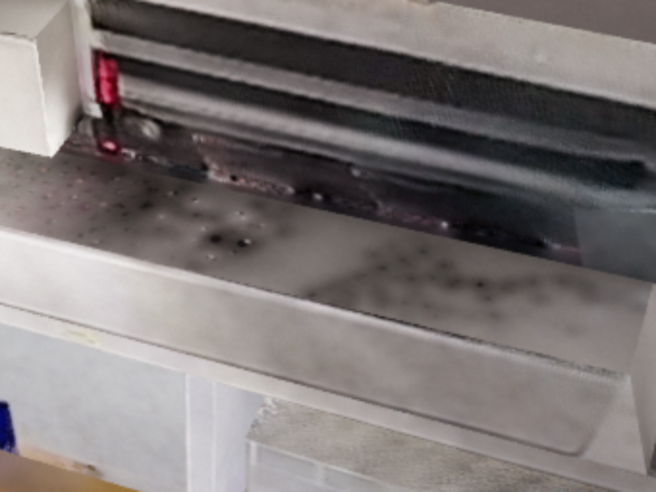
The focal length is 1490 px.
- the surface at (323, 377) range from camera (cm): 60.6
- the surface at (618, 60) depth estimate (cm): 53.5
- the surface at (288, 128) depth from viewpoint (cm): 60.0
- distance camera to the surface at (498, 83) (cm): 55.6
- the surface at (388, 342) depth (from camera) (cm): 58.1
